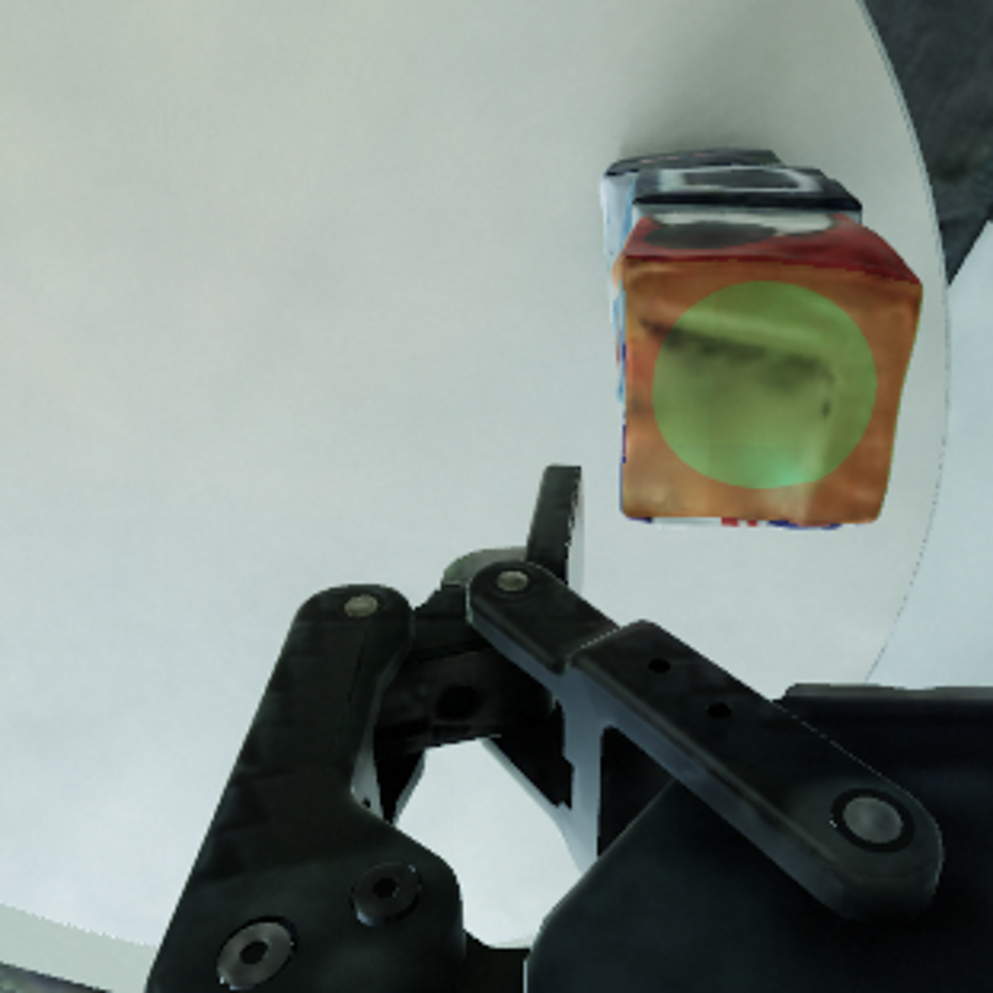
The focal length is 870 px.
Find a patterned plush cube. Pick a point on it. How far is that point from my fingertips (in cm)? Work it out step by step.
Where the fingertips would meet: at (805, 484), depth ≈ 17.3 cm
Patterned plush cube: at (700, 193), depth ≈ 30.0 cm
Forward = object depth − fingertip depth = 30.0 − 17.3 = 12.7 cm
Right of the fingertips ≈ -0.9 cm
Down from the fingertips ≈ -9.9 cm
Total distance = √(forward² + right² + down²) = √(12.7² + (-0.9)² + (-9.9)²) = 16.1 cm
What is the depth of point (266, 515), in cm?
53.9
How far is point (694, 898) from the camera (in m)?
0.076
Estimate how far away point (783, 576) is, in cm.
55.0
